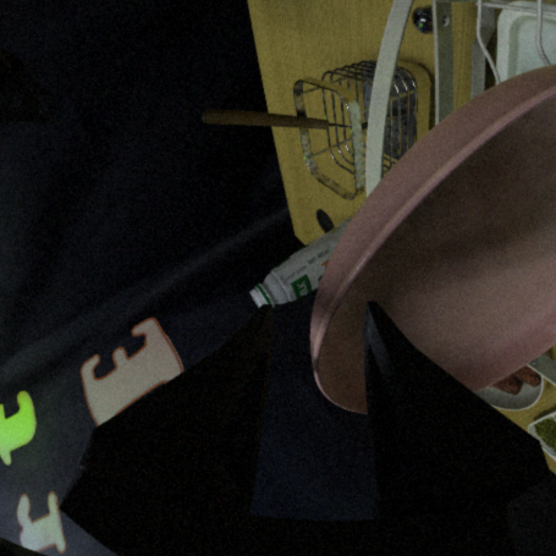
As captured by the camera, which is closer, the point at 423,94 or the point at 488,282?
the point at 488,282

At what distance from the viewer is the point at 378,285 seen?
129 mm

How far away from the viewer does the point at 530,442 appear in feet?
0.123

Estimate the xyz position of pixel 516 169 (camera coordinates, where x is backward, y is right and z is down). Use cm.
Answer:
(-9.4, 8.8, -3.8)

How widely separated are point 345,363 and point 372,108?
12.9cm

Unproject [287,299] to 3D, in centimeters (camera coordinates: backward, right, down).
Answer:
(-46.3, 1.3, 3.1)

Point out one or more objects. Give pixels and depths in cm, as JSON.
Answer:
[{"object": "dish rack", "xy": [385, 69], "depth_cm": 12.9}, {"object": "spoon", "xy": [220, 116], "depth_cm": 25.5}, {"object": "metal wire basket", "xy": [356, 115], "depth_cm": 20.5}]

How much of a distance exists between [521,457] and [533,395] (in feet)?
1.292

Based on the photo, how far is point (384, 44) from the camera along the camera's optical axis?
12.5 cm

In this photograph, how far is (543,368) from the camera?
19.4cm

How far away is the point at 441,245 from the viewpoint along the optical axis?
0.117 meters

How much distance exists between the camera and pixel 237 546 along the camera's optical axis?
36 mm

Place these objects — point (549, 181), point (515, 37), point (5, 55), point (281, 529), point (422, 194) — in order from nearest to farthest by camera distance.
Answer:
1. point (281, 529)
2. point (422, 194)
3. point (549, 181)
4. point (515, 37)
5. point (5, 55)

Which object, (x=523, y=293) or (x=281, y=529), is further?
(x=523, y=293)

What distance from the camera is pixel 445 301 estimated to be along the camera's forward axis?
0.147 m

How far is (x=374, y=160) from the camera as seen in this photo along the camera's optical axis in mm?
160

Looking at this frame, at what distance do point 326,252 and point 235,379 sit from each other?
0.400 m

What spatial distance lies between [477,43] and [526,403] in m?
0.399
